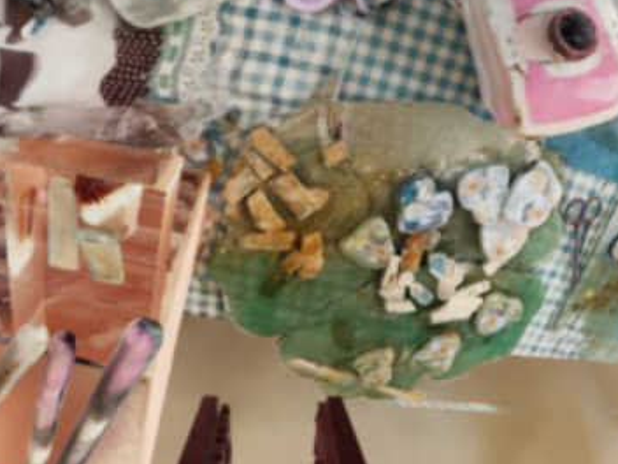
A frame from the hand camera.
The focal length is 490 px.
Estimate depth: the green scalloped slab at (337, 303).
[A] 25.6 cm [B] 14.8 cm [C] 44.1 cm
C
between the spot at pixel (394, 225) and the spot at pixel (504, 412) which is further from camera
[A] the spot at pixel (394, 225) [B] the spot at pixel (504, 412)
B
Between the spot at pixel (297, 382) and the green scalloped slab at (337, 303), how far is it?
[A] 14.3 cm [B] 26.7 cm
B
Give me the depth of the spot at pixel (276, 326).
[A] 44.7 cm [B] 29.5 cm
A
What's the camera depth reading for the spot at pixel (297, 382)?
[A] 18.3 cm [B] 9.6 cm [C] 34.7 cm [D] 66.1 cm
D
